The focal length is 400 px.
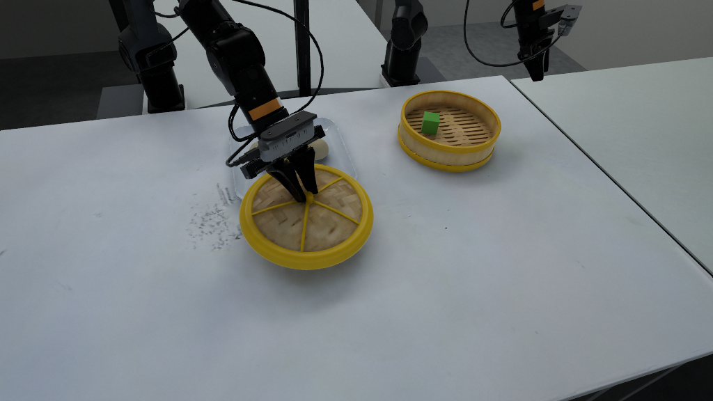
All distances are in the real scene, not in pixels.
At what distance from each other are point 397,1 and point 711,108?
897 millimetres

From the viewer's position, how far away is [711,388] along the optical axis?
130.5 centimetres

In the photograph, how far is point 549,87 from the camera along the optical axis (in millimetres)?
1102

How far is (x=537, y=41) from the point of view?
31.88 inches

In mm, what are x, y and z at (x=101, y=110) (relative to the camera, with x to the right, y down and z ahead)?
(-623, -220, 983)

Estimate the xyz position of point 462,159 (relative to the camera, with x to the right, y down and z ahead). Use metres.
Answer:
(0.211, -0.081, 0.801)

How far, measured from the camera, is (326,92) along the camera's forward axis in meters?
1.084

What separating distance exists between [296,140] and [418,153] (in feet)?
1.195

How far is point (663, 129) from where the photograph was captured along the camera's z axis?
0.995 m

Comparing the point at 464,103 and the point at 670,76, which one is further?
the point at 670,76

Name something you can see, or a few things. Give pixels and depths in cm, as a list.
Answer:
- steamer basket (477,120): 91.1 cm

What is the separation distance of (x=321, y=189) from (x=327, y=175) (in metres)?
0.046

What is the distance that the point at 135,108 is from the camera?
0.995 m

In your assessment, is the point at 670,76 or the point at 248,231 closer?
the point at 248,231

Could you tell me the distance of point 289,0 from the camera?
4.809ft

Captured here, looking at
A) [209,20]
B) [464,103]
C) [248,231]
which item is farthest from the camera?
[464,103]

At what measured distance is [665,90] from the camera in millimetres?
1131

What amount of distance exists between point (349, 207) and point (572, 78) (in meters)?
0.875
